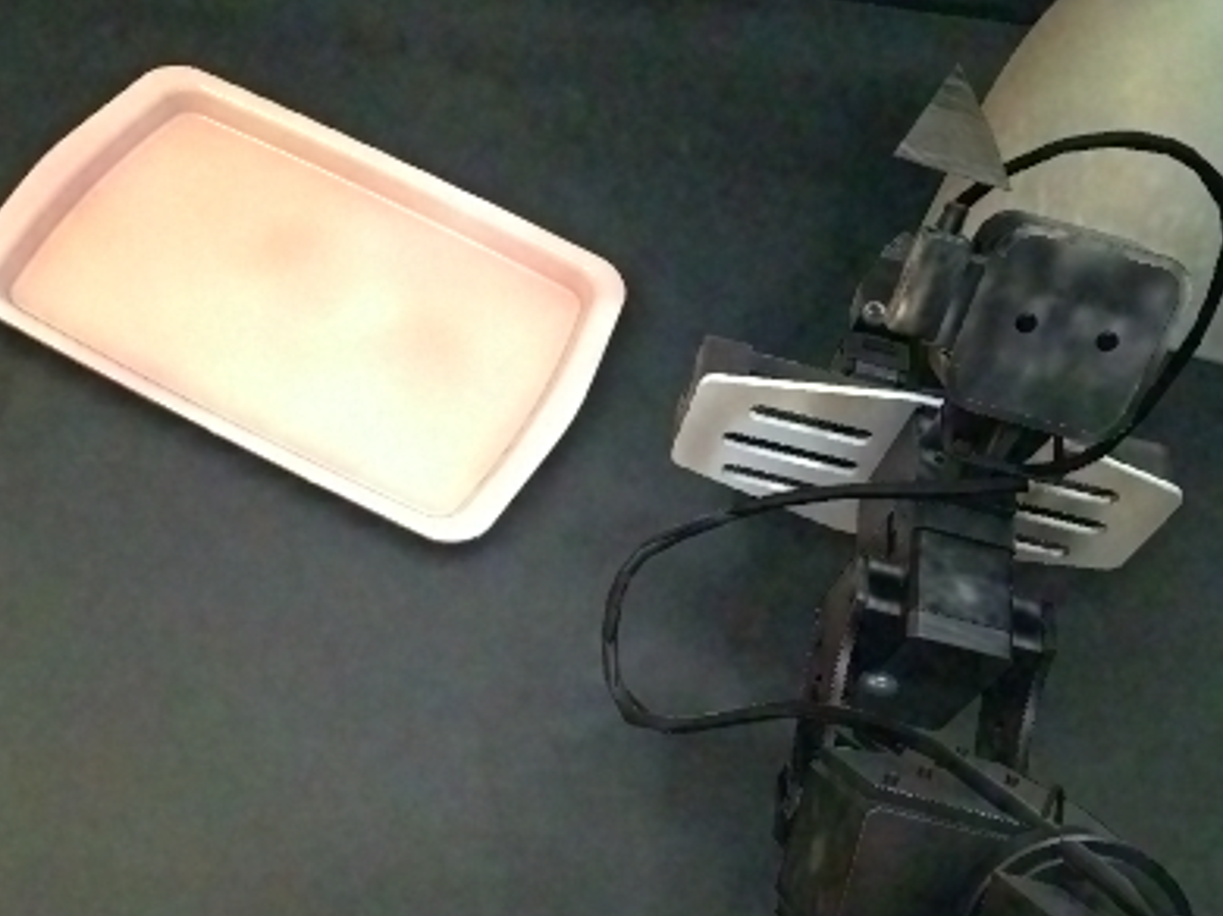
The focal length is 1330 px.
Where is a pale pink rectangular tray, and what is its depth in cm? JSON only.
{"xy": [186, 233], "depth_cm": 51.3}
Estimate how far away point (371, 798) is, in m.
0.412
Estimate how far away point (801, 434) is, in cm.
41.1
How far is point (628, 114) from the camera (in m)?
0.583
